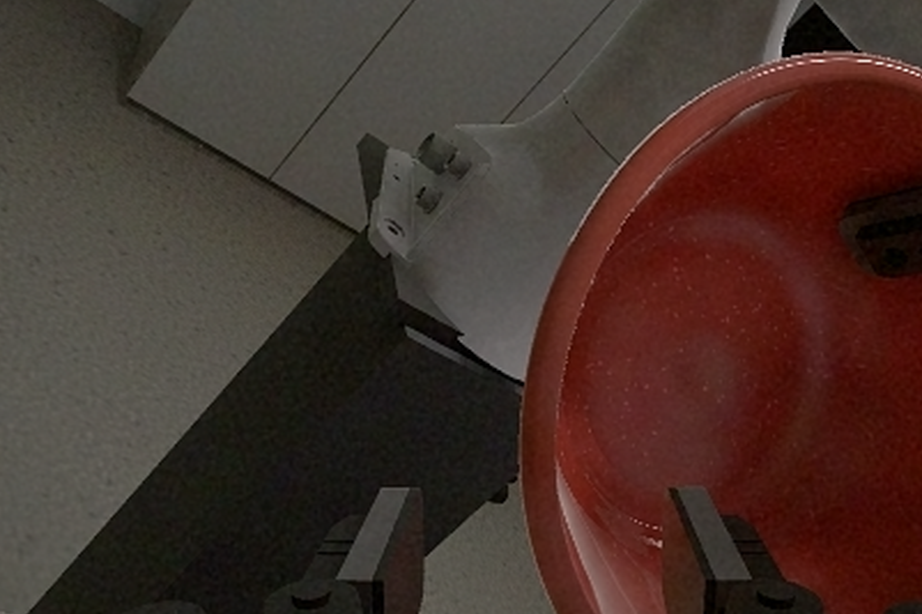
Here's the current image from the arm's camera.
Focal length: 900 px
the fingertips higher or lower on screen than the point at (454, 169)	lower
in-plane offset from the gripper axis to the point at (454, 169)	5.3 cm left, then 5.1 cm up
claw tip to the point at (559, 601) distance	2.7 cm
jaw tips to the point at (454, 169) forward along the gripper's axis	41.8 cm
